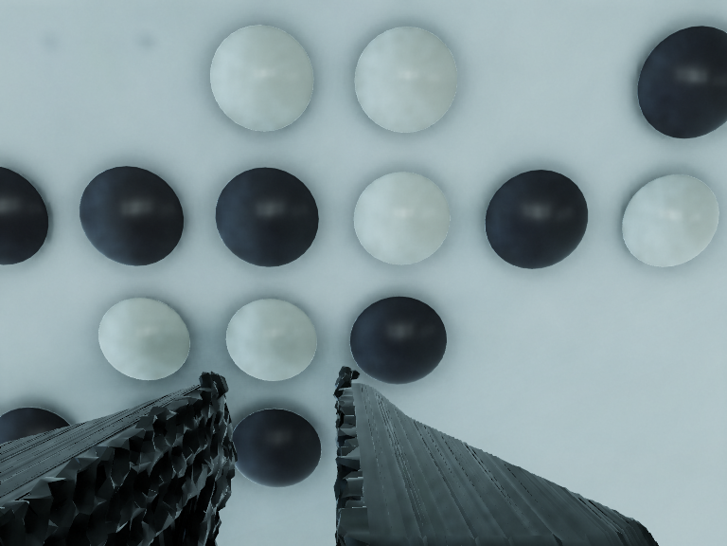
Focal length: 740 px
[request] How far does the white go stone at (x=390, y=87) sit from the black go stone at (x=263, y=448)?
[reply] ~7.2 cm
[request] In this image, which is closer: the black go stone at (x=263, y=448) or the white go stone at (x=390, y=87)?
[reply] The white go stone
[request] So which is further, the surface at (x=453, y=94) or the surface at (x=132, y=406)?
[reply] The surface at (x=132, y=406)
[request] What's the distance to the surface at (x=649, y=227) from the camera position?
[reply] ~13.0 cm
